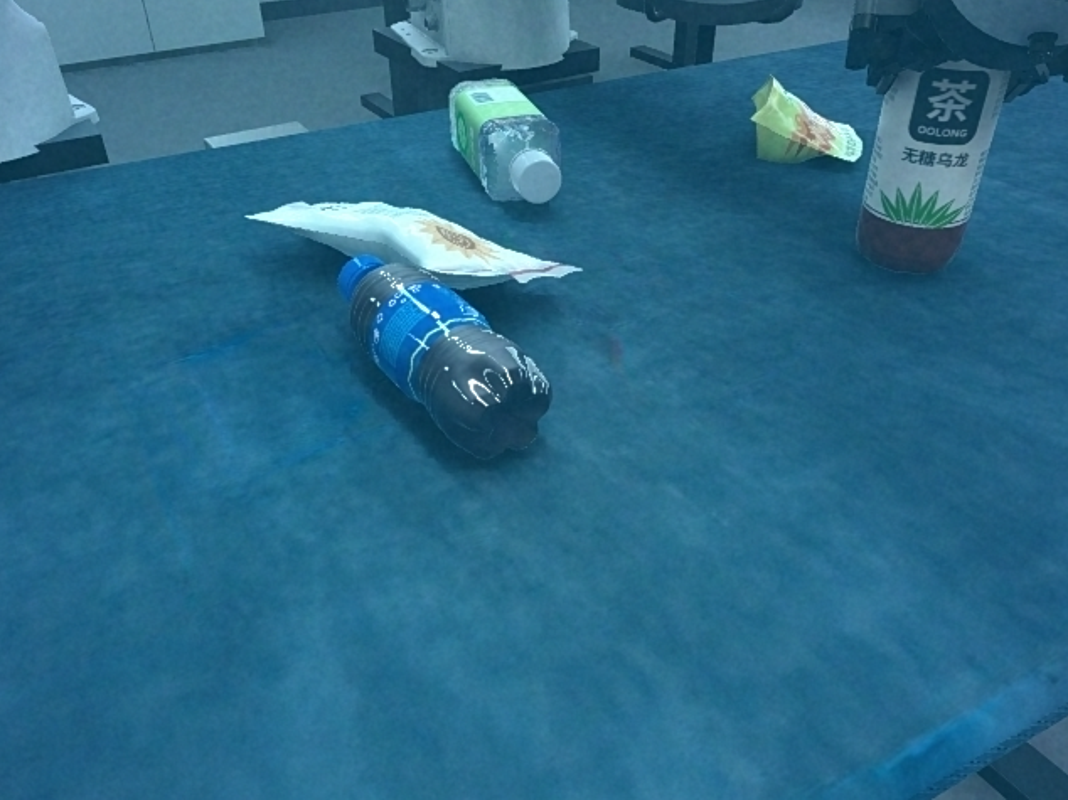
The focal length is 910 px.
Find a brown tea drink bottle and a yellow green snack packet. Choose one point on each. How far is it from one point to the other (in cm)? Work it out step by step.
Brown tea drink bottle: pixel (930, 118), depth ≈ 53.1 cm
Yellow green snack packet: pixel (779, 110), depth ≈ 73.8 cm
Gap in the image plane ≈ 7.9 cm
Depth gap = 73.8 - 53.1 = 20.7 cm
Distance = √(gap in the image plane² + depth gap²) = √(7.9² + 20.7²) = 22.2 cm
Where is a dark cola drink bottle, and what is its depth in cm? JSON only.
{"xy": [459, 384], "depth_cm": 40.7}
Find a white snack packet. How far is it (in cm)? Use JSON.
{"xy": [331, 221], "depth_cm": 54.6}
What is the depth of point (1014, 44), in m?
0.41
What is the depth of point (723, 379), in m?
0.49
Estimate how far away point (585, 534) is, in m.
0.39
